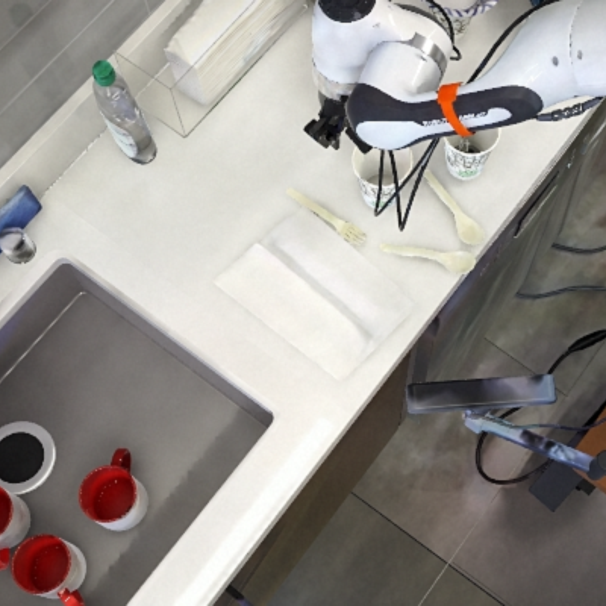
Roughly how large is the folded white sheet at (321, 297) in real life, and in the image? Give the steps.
Physical span ≈ 24.2 cm
Edge pixels: (257, 242), (377, 345)
Span in the image = √((377 - 257)² + (345 - 242)²) = 158 px
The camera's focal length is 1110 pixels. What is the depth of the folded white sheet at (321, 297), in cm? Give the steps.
Depth = focal length · physical span / span in the image = 1110 · 24.2 / 158 = 170.0 cm
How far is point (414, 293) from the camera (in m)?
1.673
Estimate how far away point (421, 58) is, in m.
1.370
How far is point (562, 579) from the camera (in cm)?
239.7
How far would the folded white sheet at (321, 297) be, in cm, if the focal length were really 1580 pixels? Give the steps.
Depth = focal length · physical span / span in the image = 1580 · 24.2 / 158 = 242.0 cm
